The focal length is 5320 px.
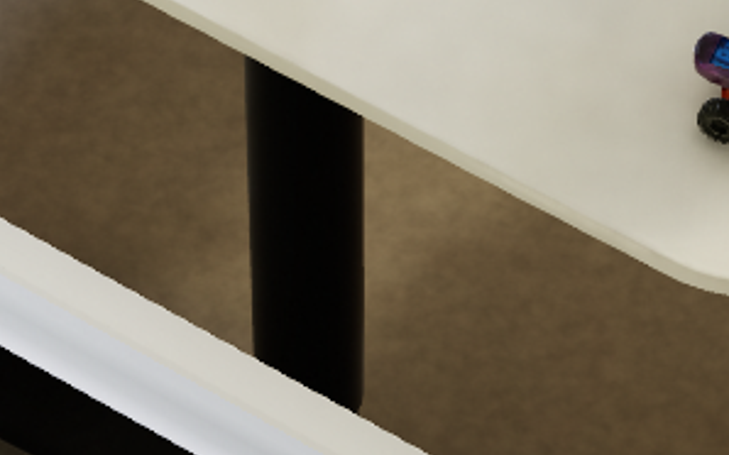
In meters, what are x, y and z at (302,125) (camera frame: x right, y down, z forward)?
(-0.036, -0.059, 3.087)

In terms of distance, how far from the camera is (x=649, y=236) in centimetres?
277.3

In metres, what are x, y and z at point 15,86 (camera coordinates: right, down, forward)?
(-0.247, -0.100, 3.765)

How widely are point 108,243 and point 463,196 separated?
0.25m

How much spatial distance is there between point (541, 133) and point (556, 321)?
2.766ft

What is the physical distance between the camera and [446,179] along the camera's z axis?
3.72m

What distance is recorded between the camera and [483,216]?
369.8 cm

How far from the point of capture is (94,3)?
380.9 cm

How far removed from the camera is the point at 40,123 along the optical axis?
3.75m

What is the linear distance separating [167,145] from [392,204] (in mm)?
166

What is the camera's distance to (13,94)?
376.1cm

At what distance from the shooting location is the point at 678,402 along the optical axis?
3608 mm

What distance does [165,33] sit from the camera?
149.33 inches

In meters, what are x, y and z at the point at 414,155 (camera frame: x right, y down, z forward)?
(0.035, -0.051, 3.729)

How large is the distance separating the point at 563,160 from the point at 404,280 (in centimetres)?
87.2

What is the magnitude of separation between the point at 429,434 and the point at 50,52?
42.1 cm

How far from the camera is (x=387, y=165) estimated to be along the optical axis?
372.4cm

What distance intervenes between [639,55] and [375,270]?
0.85 m
